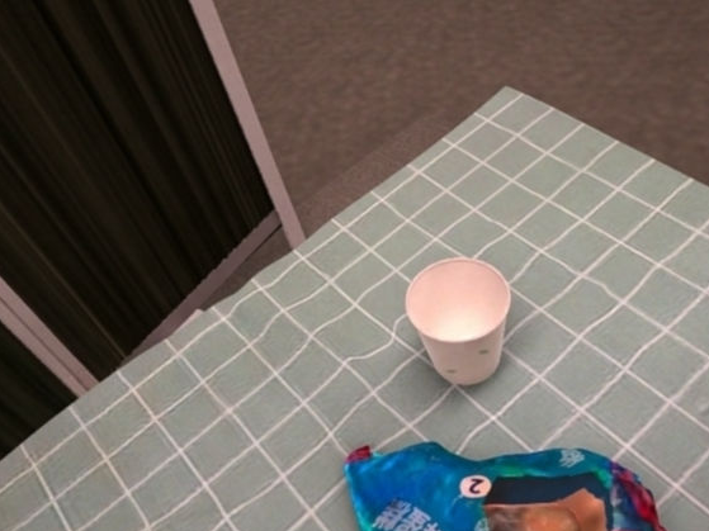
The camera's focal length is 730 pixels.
Give me the range from the camera to the spot at pixel (28, 482). Give it in inches.
About 23 in from the camera.
camera to the white cup seen at (461, 304) distance pls
Give it in inches.
It's 22 in away.
In this picture, how far from the camera is the spot at pixel (424, 292) in inches?
Roughly 21 in.
how far is the white cup seen at (461, 304) from the spot at pixel (494, 207) in real life
Give it in inches.
5 in
Give the depth of the spot at pixel (690, 290) relative to the camera. Give it in inches.
Close to 22 in.
Find the distance between the spot at pixel (202, 427) and the spot at pixel (28, 482). Give it in inches.
Around 6 in, point to point.
From the camera, how far is the spot at pixel (202, 427) in inches?
It's 23 in away.
is the spot at pixel (184, 303) more distant from the lens than the spot at pixel (338, 318)
yes
